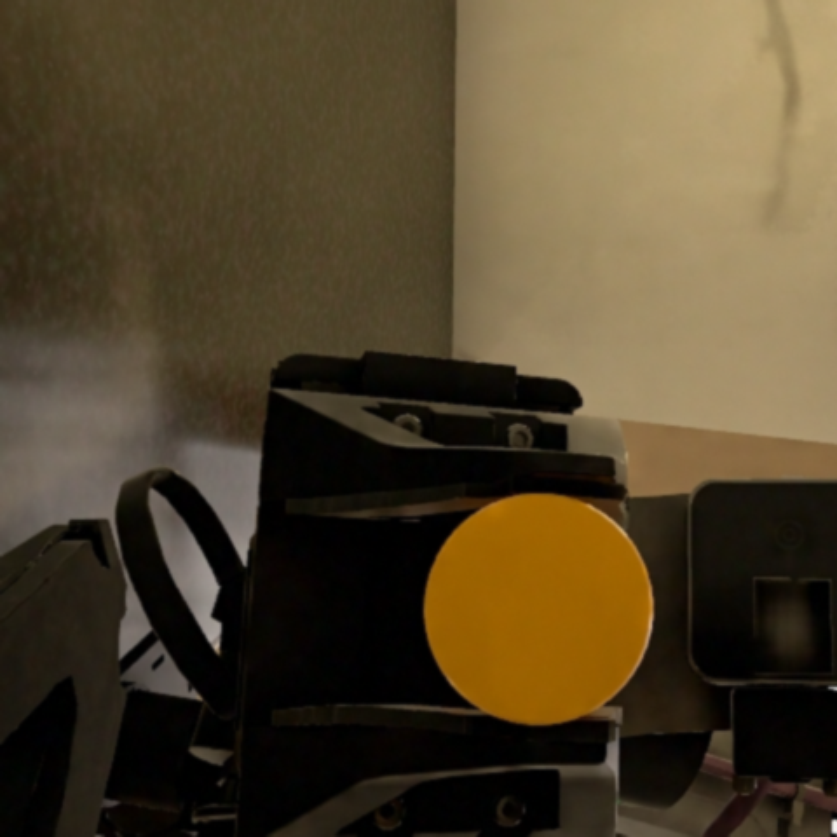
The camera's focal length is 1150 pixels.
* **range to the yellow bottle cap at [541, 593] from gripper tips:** 37 mm
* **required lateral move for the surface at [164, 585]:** left
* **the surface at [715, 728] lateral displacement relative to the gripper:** right 35 mm
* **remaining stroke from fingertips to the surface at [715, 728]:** 79 mm
